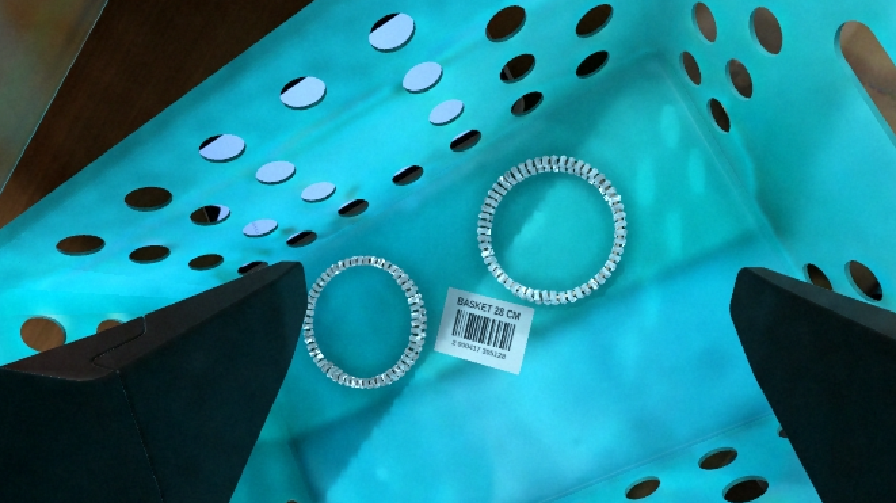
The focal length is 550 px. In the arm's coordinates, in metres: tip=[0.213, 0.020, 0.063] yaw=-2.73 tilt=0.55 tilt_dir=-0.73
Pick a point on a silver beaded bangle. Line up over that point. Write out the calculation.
Silver beaded bangle: at (411, 290)
Going straight down, the gripper lands at: (571, 291)
Gap right in the image ~ -0.072 m
Gap up in the image ~ 0.000 m
Image right, in the arm's axes = (cos(yaw), sin(yaw)) = (cos(-2.73), sin(-2.73)) = (-0.916, -0.400)
Image up, in the arm's axes = (-sin(yaw), cos(yaw)) = (0.400, -0.916)
Move = gap right * image right + gap up * image up = -0.072 * (-0.916, -0.400) + 0.000 * (0.400, -0.916) = (0.066, 0.029) m
New position = tip + move = (0.213, 0.020) + (0.066, 0.029) = (0.279, 0.049) m
Distance to move = sqrt(0.066**2 + 0.029**2) = 0.072 m
Already lined up (within 0.02 m)? 0.072 >= 0.02, so no
